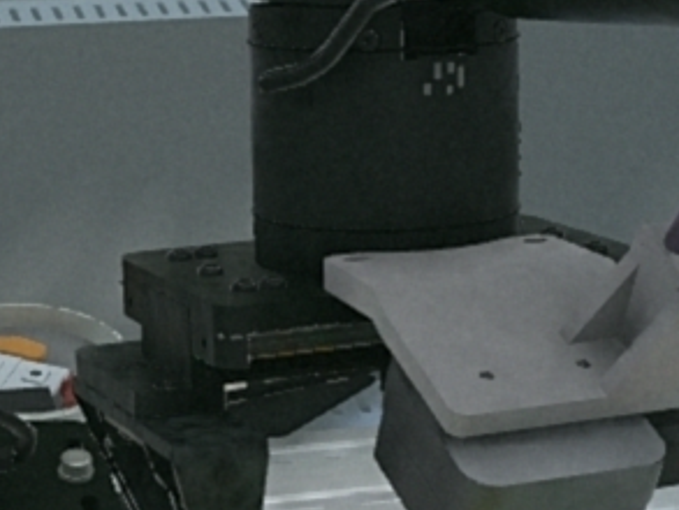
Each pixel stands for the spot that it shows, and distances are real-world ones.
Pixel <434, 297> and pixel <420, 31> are 6 cm apart.
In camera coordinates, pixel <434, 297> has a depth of 44 cm.
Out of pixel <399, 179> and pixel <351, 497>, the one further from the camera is pixel <351, 497>.
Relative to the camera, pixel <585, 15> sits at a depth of 44 cm.
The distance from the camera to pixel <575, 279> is 45 cm.
